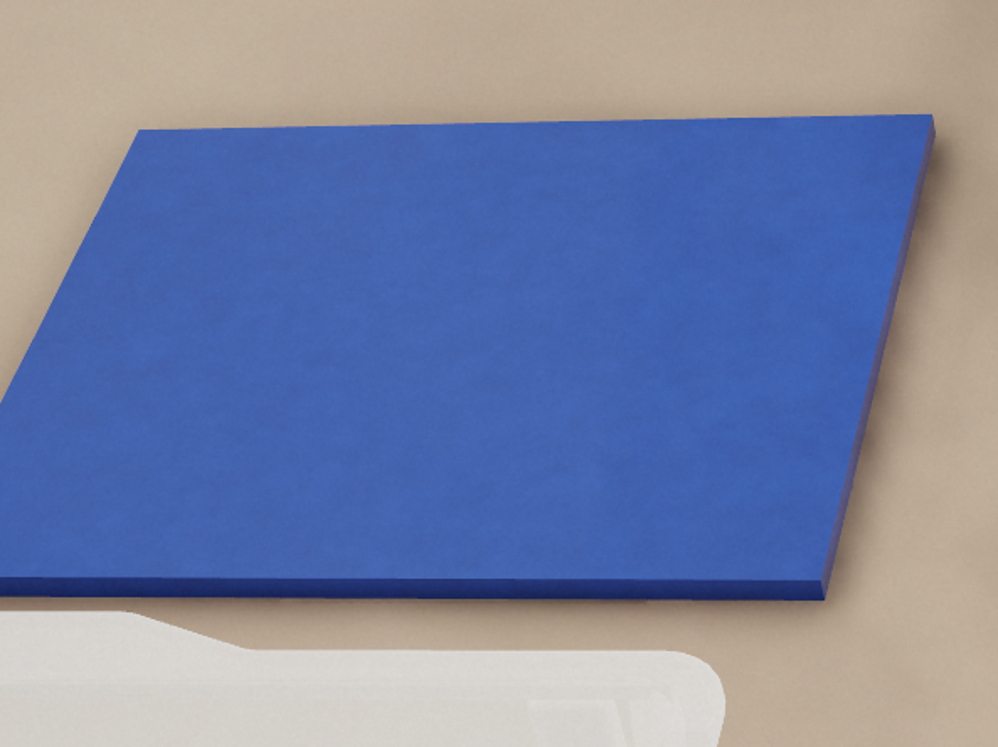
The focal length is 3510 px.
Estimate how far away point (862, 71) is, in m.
0.594
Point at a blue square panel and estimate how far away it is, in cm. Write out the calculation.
Pixel: (660, 364)
Edges: (23, 357), (881, 357)
Span in pixels = 881 - 23 = 858 px
Real span ~ 13.9 cm
Distance = focal length * real span / span in pixels = 3510 * 13.9 / 858 = 56.9 cm
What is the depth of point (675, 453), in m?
0.520
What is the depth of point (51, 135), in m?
0.609
